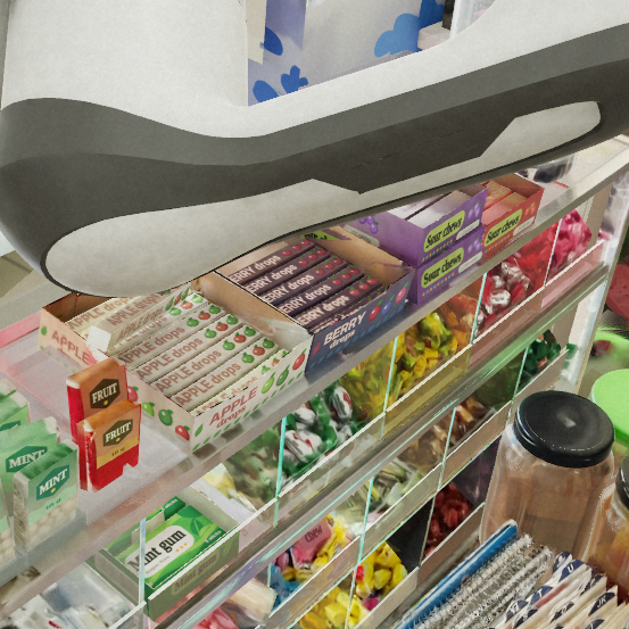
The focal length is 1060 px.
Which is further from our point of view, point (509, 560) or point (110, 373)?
point (509, 560)

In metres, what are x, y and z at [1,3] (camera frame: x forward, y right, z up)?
(0.411, -0.124, 0.123)

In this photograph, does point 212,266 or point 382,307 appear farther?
point 382,307

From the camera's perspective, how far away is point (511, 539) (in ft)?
3.508

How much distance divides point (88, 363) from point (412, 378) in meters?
0.328

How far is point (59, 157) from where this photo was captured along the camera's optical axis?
13.90 inches

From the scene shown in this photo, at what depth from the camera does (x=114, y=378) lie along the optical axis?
63.7 centimetres

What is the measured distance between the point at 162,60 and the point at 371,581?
0.857 metres

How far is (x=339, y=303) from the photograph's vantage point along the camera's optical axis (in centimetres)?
79.0

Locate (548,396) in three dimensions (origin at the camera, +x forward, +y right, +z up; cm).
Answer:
(110.5, 24.3, -8.5)

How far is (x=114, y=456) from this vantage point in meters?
0.627

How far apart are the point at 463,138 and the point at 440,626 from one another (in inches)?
27.45

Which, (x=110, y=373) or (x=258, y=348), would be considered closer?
(x=110, y=373)

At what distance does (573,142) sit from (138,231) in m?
0.160

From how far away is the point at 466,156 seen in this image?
1.216 ft

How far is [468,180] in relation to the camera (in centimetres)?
39.1

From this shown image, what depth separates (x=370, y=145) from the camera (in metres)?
0.357
